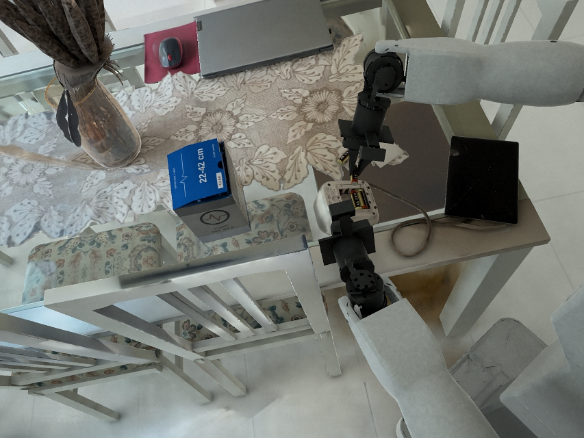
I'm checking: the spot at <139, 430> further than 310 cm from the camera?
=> Nope
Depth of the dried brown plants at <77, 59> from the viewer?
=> Approx. 86.4 cm
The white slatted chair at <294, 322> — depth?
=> Approx. 113.3 cm
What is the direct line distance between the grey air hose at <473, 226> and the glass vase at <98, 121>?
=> Approx. 83.9 cm
